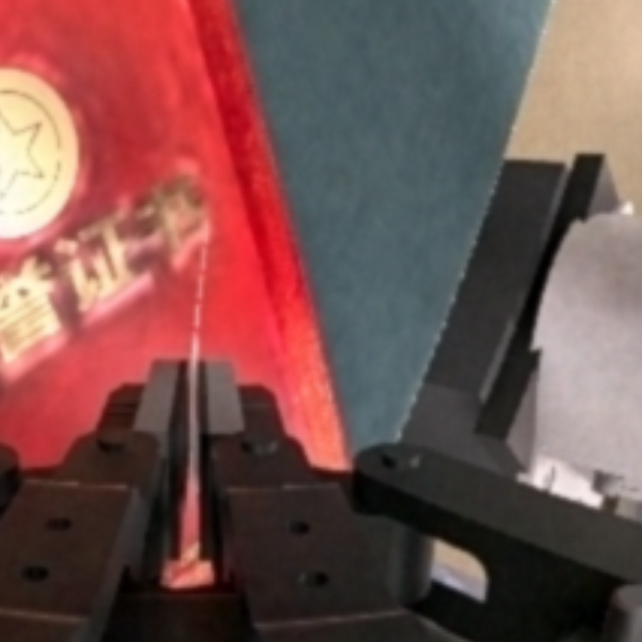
* **the spot at pixel (339, 580) distance to camera:** 67 millimeters
* **the spot at pixel (417, 239)/the spot at pixel (342, 562) farther from lens:** the spot at pixel (417, 239)
* **the spot at pixel (242, 366)/the spot at pixel (173, 125) farther from lens:** the spot at pixel (242, 366)
* **the spot at pixel (375, 4) depth estimate:** 250 millimeters
* **the spot at pixel (414, 504) z-depth:** 93 millimeters
